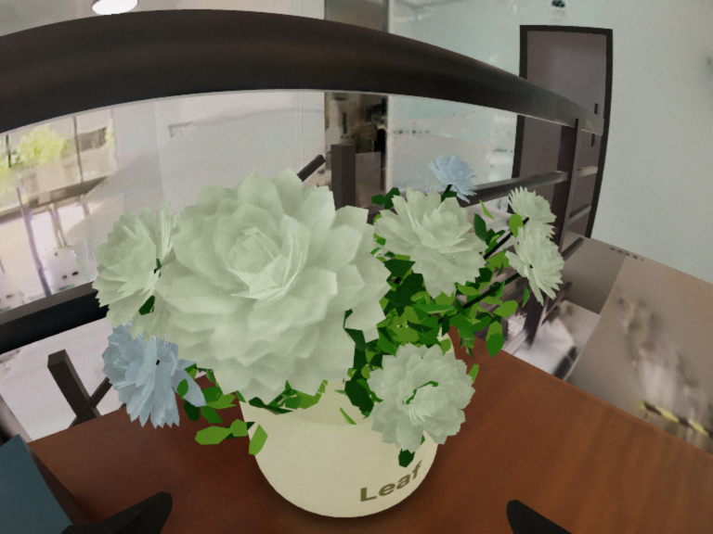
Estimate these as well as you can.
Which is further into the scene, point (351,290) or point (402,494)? point (402,494)
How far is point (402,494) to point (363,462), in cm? roughly 4.8 centimeters
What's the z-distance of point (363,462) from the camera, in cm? roughly 11.9 centimeters
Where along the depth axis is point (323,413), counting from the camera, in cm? roughly 13.4 centimeters
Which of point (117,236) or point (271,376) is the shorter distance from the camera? point (271,376)
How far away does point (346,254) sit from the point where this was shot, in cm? roughly 7.2 centimeters
